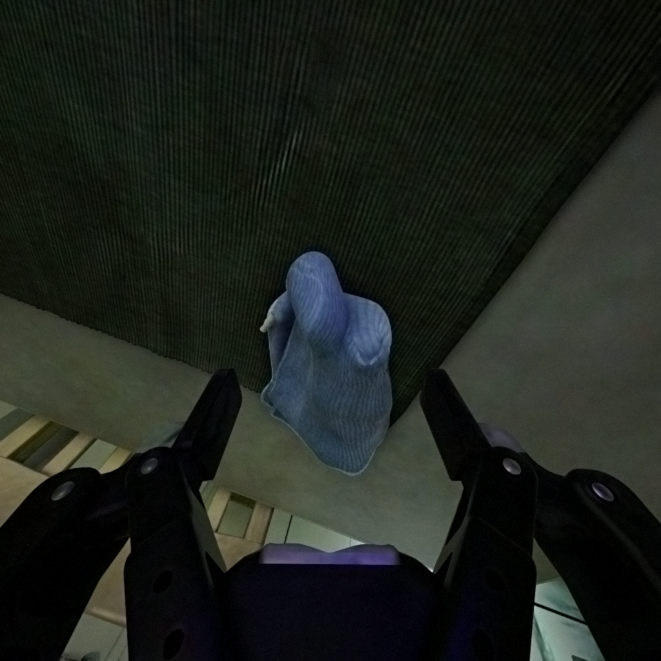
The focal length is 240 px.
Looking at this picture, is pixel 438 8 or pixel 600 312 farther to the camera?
pixel 600 312

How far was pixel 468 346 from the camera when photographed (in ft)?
0.54

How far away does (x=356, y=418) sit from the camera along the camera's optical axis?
15.7 cm

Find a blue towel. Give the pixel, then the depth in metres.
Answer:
[343,369], 0.128 metres

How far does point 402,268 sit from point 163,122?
0.497ft

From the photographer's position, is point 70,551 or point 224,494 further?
point 224,494

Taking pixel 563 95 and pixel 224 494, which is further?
pixel 224 494

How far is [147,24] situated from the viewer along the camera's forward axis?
10.7 centimetres

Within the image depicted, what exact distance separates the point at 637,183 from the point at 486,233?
6.3cm

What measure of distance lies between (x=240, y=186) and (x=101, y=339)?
8.25 inches

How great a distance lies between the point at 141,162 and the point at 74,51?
49mm

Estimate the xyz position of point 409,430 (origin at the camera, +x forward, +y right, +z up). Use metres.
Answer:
(0.216, 0.072, -0.092)

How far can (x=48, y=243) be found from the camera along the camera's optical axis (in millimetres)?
177

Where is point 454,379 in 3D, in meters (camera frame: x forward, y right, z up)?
(0.180, 0.094, -0.037)

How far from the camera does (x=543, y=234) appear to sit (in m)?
0.12

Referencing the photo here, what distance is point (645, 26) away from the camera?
8.5 centimetres

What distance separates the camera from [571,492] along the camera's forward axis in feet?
0.20

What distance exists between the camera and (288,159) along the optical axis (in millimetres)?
124
